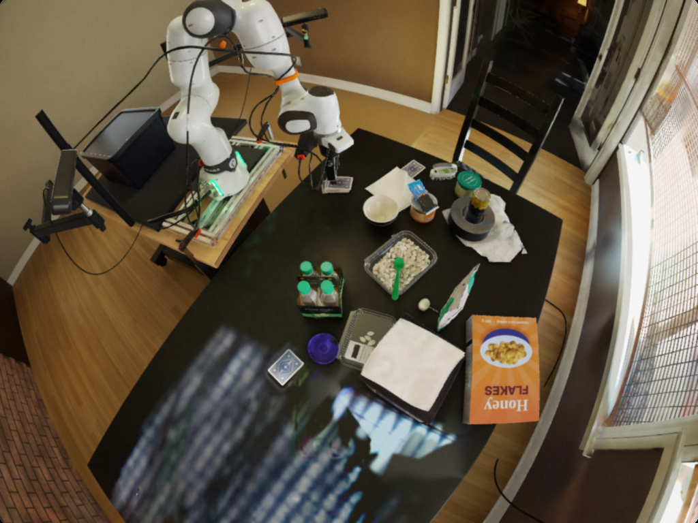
The depth of the cream bowl at pixel column 372, row 209 is 98 centimeters.
The distance between the lens and the point at column 529, row 400 is 62 centimeters.
Of the pair the chair at pixel column 527, row 163 and the orange box at pixel column 509, row 366, the one farther out is the chair.
The distance from the camera to the dark grey tape roll at pixel column 476, row 234 is 88 centimeters.
From the lens, the clear plastic container at pixel column 390, row 243 is about 87 centimeters away.
The range from the camera to the point at column 470, row 323 is 75 centimeters.
